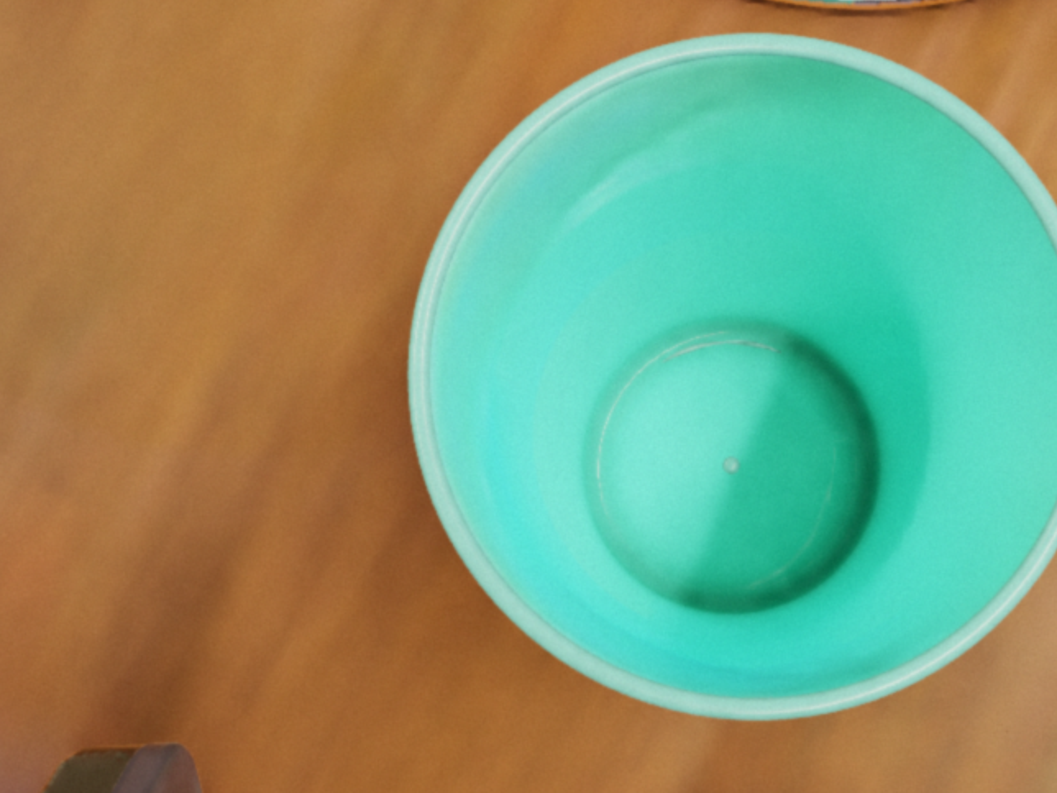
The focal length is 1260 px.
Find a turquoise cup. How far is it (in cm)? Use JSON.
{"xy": [803, 462], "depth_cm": 15.5}
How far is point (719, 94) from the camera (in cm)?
10.0
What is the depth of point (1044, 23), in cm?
16.3
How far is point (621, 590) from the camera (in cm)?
13.3
